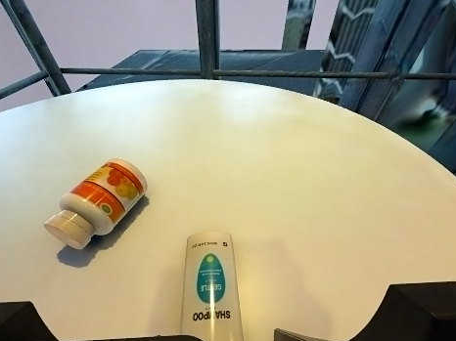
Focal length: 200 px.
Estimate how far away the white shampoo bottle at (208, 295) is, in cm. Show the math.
Actual span ≈ 4.4 cm
Endpoints: (182, 298), (237, 292)
Span in pixels = √((237 − 182)² + (298 − 292)²) = 55 px
Distance from the camera = focal length × actual span / span in pixels = 200 × 4.4 / 55 = 16.0 cm
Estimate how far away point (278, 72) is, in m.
1.12
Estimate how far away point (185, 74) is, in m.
1.16
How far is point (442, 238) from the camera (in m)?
0.22
